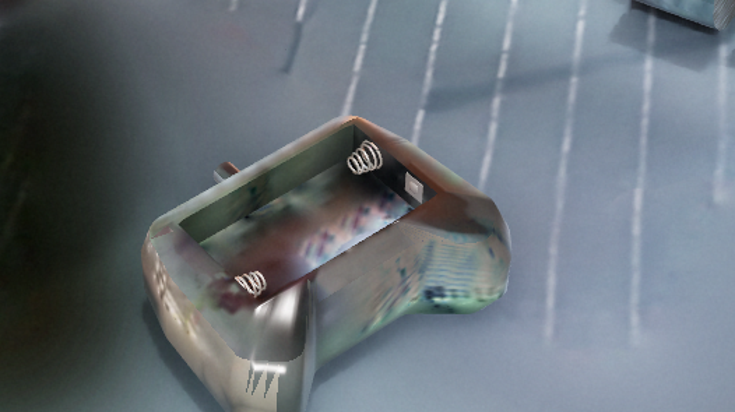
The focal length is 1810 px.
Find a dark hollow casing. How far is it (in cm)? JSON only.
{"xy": [308, 224], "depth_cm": 44.1}
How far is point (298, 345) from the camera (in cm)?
40.5
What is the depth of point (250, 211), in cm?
44.3
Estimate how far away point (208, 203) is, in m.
0.431
